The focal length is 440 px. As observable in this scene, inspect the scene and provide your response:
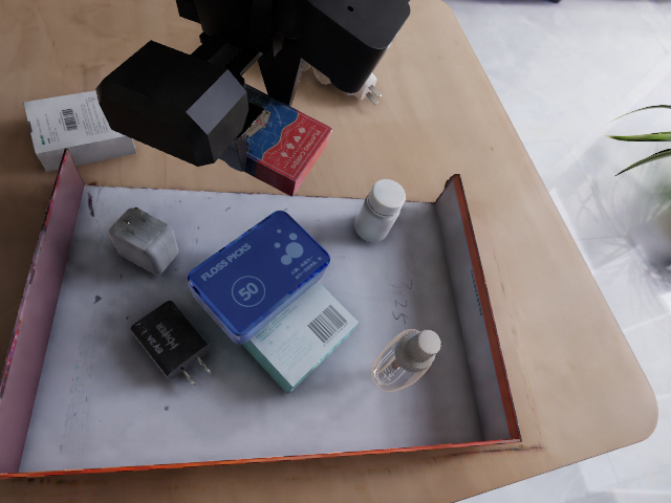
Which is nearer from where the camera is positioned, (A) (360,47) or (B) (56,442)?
(A) (360,47)

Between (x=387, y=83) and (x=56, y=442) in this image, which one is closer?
(x=56, y=442)

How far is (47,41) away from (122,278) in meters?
0.29

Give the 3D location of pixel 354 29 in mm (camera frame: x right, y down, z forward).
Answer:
(9, -101, 198)

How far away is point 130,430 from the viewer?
300 mm

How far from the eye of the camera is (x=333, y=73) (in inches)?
8.57

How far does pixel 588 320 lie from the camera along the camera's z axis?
1.372 ft

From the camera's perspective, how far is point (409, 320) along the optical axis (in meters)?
0.38

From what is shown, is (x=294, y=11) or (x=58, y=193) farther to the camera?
(x=58, y=193)

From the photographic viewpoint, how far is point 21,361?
0.913ft

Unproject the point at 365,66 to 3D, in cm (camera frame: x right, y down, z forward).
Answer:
(1.4, -8.9, 20.9)

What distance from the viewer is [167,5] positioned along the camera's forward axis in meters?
0.51

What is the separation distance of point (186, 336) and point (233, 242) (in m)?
0.08

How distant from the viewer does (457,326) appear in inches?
15.18

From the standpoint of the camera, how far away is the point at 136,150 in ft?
1.34

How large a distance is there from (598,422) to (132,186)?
45.3 cm

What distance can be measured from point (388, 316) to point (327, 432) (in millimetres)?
107

